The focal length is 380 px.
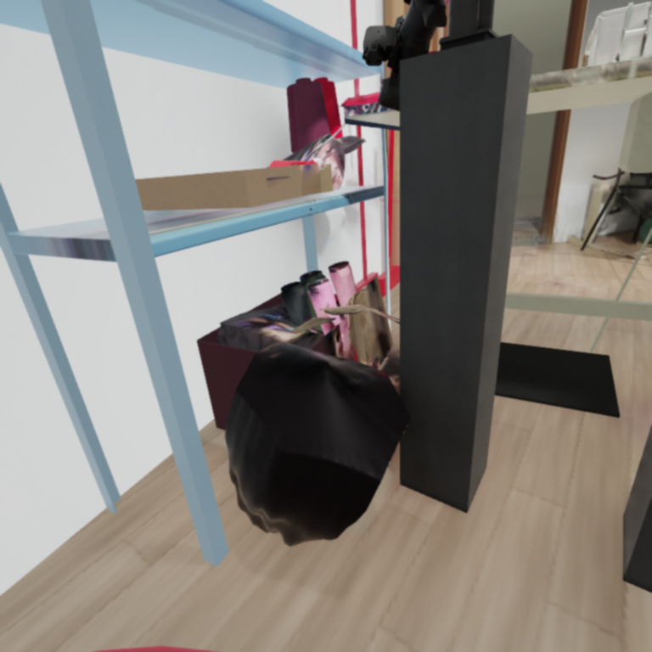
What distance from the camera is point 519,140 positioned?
1.857 ft

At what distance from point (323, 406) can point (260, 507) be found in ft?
0.638

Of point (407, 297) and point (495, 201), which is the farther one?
point (407, 297)

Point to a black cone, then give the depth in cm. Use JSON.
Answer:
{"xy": [296, 306], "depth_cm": 96.0}

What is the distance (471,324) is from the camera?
59.2 centimetres

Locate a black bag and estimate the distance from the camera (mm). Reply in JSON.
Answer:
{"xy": [303, 402], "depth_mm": 603}

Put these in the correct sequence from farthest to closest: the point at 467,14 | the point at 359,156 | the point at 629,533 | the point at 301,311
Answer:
the point at 359,156
the point at 301,311
the point at 629,533
the point at 467,14

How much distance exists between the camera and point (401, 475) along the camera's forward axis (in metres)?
0.799

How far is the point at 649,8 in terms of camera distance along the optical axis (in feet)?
2.252

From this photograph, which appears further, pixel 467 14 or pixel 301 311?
pixel 301 311

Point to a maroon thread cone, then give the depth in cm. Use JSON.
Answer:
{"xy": [311, 104], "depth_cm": 97.7}

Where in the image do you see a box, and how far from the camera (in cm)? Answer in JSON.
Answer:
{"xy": [235, 187], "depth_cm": 65.9}

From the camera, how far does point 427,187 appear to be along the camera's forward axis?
21.88 inches

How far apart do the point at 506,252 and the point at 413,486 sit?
49.6cm

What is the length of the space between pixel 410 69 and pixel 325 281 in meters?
0.529

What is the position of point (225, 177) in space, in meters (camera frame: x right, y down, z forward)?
(-0.174, -0.257, 0.661)

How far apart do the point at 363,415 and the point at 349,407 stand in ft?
0.082

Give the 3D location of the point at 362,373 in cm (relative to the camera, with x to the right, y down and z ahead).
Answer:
(6.5, 8.5, 69.1)

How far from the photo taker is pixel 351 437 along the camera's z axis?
1.826ft

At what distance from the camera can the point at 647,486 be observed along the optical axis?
56.7 centimetres

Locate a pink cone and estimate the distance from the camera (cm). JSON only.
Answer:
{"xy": [340, 287], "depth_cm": 108.4}

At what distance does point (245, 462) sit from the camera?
2.022 ft
